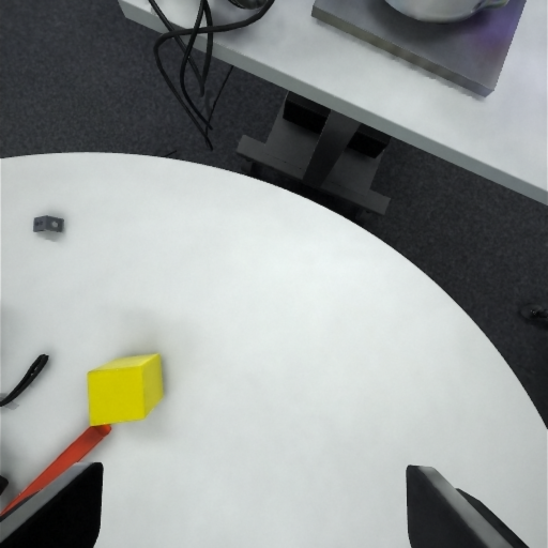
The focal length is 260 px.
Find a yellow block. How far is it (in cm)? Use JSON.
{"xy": [110, 397], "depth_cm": 23.7}
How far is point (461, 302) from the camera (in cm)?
105.6
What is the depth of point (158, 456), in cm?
28.3
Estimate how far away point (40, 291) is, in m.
0.286
